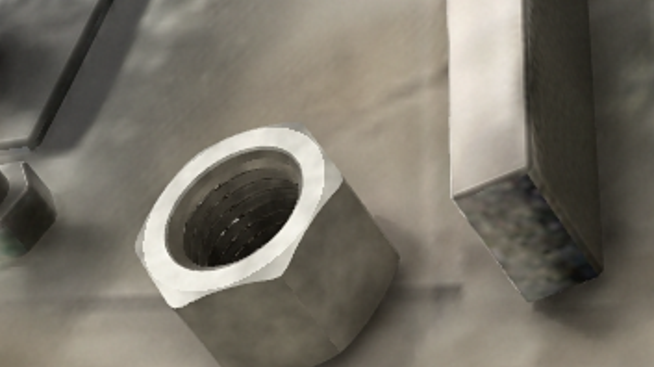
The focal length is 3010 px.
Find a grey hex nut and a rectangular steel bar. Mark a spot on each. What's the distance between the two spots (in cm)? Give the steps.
Grey hex nut: pixel (273, 260), depth ≈ 36.3 cm
Rectangular steel bar: pixel (530, 86), depth ≈ 35.9 cm
Offset across the image ≈ 3.8 cm
Depth offset = 36.3 - 35.9 = 0.4 cm
Straight-line distance = √(offset across the image² + depth offset²) = √(3.8² + 0.4²) = 3.8 cm
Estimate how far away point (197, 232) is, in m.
0.382
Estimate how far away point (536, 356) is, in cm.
35.6
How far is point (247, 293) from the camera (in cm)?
36.4
